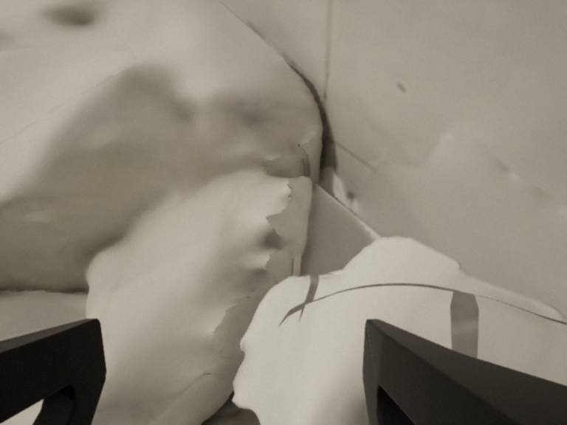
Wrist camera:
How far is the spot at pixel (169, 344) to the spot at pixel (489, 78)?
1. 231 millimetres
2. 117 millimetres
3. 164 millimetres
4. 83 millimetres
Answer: 1
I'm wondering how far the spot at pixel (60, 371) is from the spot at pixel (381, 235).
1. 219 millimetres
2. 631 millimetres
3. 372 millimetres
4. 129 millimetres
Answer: 3
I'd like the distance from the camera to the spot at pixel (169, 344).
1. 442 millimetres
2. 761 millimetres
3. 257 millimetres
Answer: 3
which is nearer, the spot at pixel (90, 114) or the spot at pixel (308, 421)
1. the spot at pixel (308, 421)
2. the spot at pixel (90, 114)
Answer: 1
